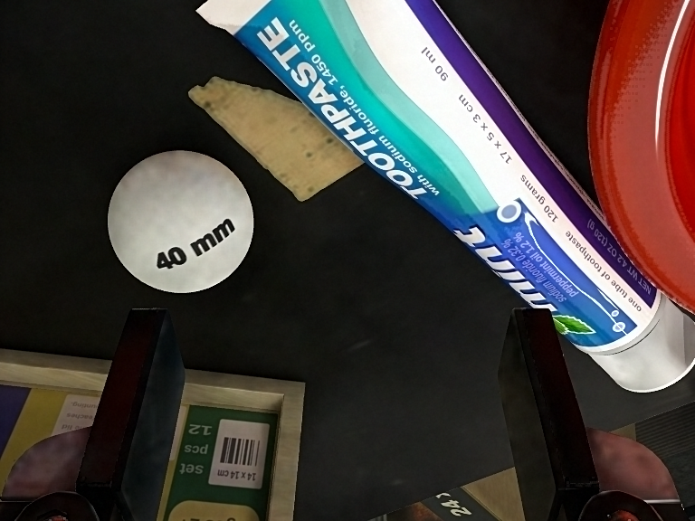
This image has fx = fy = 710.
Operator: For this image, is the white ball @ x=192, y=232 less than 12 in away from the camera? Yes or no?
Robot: Yes.
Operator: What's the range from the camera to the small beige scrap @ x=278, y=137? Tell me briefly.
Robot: 8.0 in from the camera.
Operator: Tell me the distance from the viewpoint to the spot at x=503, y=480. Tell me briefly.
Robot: Close to 21.5 in.
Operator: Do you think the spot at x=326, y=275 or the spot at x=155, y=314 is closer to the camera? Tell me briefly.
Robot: The nearer one is the spot at x=155, y=314.
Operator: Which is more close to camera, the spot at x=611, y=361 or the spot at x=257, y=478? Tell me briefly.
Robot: The spot at x=611, y=361 is the nearer one.
